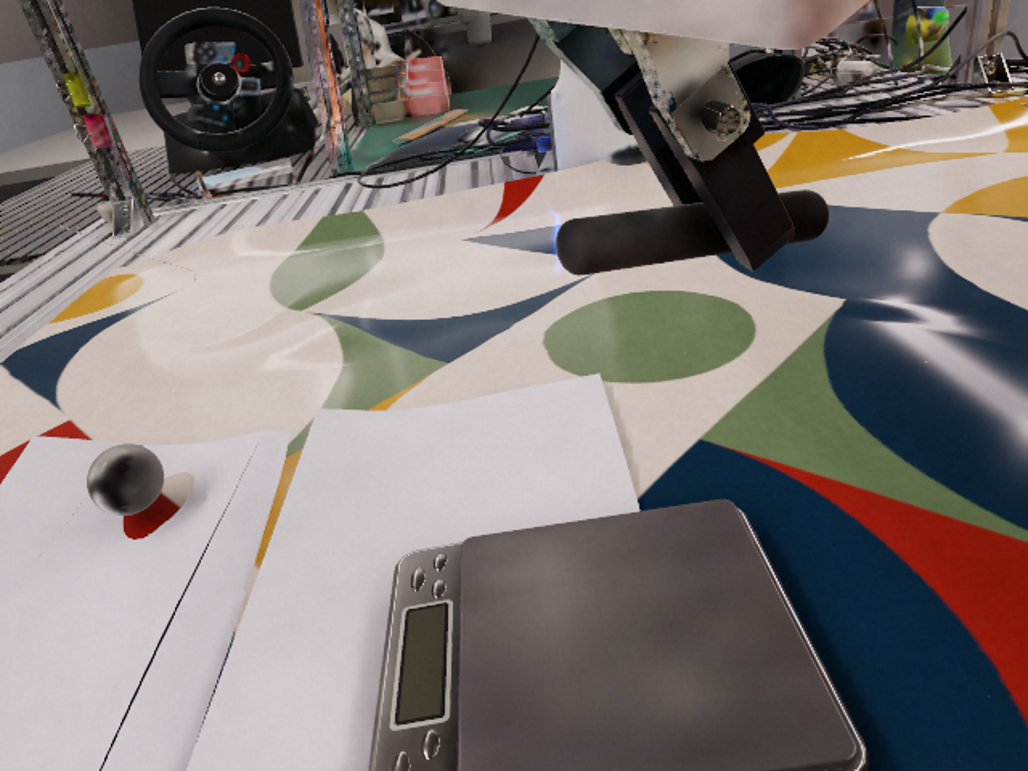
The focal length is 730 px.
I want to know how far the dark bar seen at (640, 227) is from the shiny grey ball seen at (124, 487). about 9.8 in
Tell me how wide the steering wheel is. about 10.0 in
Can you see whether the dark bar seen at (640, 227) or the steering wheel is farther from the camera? the steering wheel
